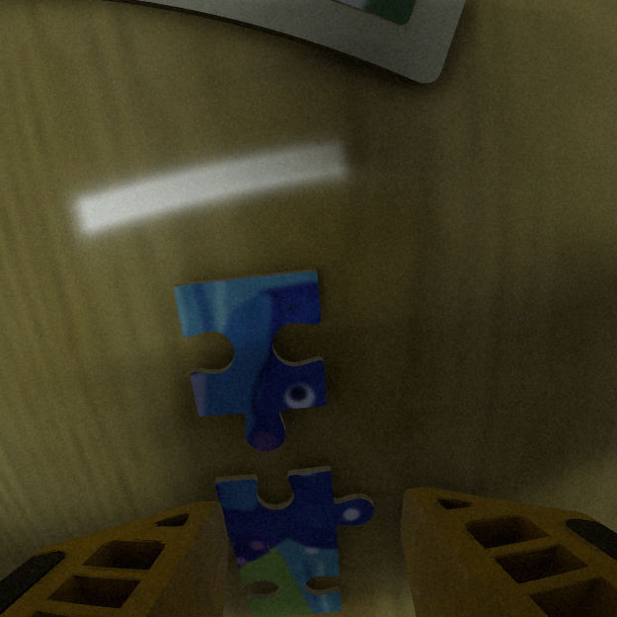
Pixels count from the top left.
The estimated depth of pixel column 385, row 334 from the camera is 95 millimetres.
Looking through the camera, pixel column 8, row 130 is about 76 millimetres away.
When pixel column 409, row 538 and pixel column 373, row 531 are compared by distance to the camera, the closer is pixel column 409, row 538.
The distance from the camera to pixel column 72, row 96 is 76 millimetres.
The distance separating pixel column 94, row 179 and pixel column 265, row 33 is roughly 43 millimetres.
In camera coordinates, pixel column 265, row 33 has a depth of 76 millimetres.
